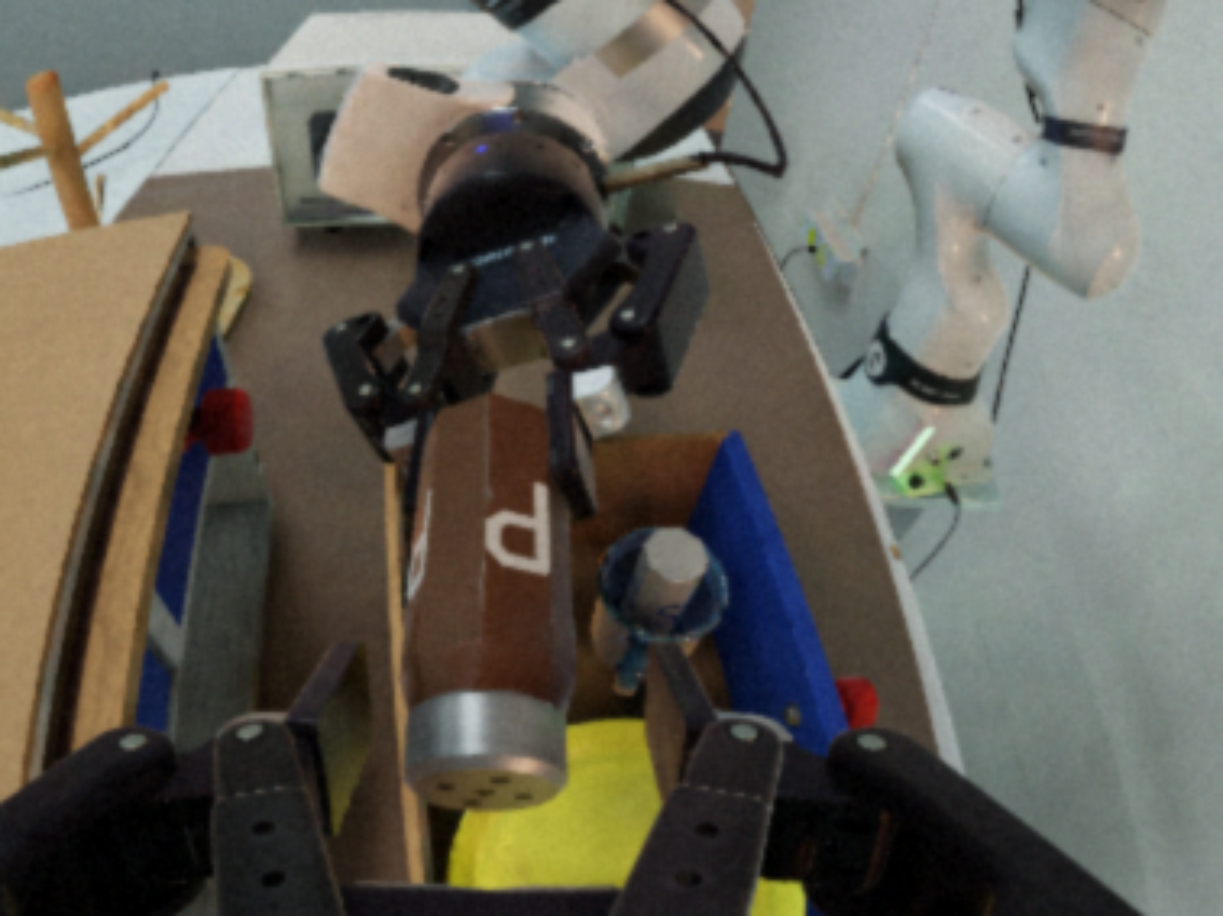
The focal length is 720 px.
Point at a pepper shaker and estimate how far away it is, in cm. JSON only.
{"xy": [467, 716], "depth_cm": 12.6}
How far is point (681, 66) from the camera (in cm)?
27.8
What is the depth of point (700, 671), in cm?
45.3
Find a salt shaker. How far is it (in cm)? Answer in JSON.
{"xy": [645, 597], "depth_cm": 39.7}
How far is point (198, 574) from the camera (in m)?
0.448
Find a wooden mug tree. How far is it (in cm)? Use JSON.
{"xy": [76, 192], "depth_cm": 39.5}
